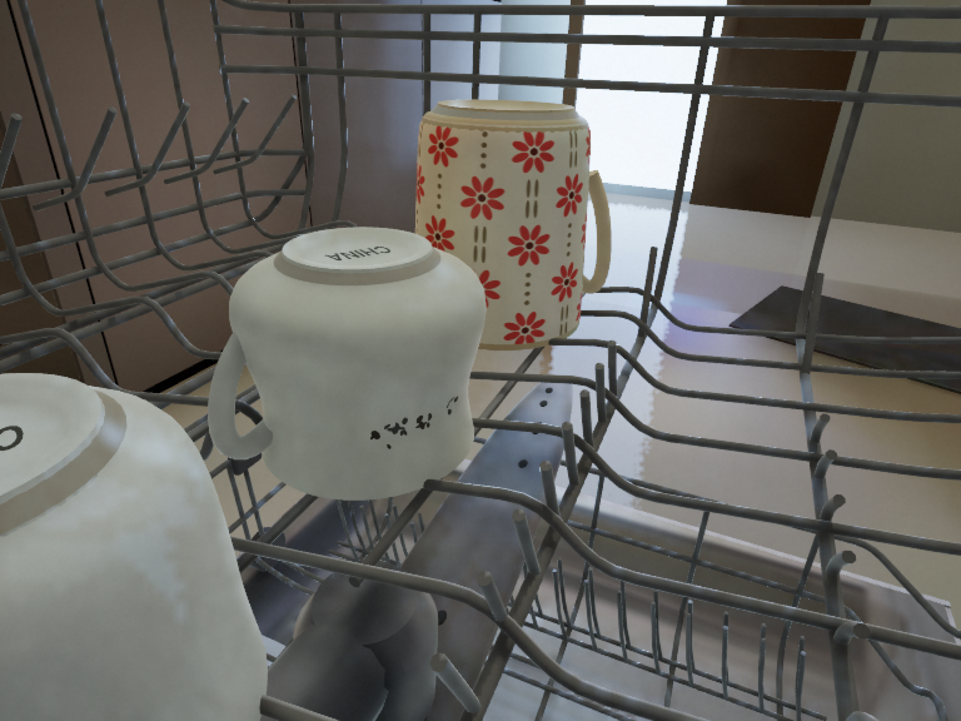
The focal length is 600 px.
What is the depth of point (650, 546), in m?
0.462
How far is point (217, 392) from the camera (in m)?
0.163
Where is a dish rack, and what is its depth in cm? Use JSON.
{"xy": [800, 662], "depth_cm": 37.6}
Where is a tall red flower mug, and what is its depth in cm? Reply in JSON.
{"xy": [494, 207], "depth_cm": 23.3}
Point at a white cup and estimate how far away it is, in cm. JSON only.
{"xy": [384, 377], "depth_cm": 15.2}
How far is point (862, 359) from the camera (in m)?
1.325
